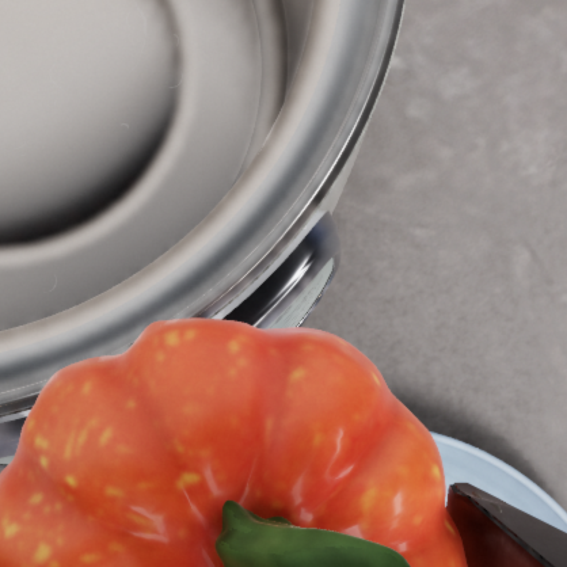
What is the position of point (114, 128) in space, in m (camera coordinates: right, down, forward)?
(-0.057, -0.052, 0.261)

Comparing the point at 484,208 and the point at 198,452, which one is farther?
the point at 484,208

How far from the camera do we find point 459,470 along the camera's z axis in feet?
0.952

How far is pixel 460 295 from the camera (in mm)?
314

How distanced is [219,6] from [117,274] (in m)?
0.099

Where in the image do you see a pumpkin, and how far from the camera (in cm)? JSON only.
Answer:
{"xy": [303, 555], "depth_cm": 9.0}

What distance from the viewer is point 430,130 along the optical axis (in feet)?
1.059

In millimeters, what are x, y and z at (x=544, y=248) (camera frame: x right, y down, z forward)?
(104, -13, 320)

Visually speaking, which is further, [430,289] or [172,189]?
[430,289]

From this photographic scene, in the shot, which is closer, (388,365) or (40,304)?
(40,304)

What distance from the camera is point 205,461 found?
0.342ft

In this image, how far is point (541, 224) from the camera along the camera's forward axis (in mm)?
322

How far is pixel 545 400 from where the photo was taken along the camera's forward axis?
1.022ft

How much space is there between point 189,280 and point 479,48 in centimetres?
20.7

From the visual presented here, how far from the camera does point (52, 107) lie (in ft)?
0.850

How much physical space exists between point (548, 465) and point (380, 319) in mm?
87

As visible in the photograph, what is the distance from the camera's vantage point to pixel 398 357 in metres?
0.308

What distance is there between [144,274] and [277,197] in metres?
0.036
